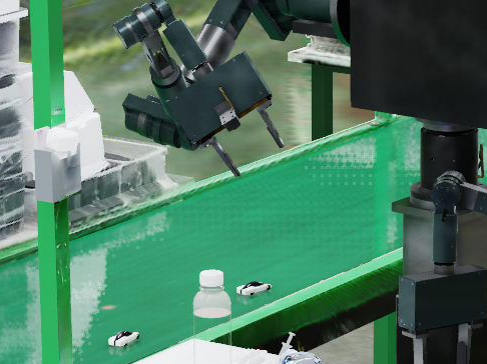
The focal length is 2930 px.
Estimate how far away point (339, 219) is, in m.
6.004
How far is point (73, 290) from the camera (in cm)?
552.4
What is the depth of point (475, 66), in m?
4.916
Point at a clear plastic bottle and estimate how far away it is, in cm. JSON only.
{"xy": [219, 318], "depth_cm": 482.8}
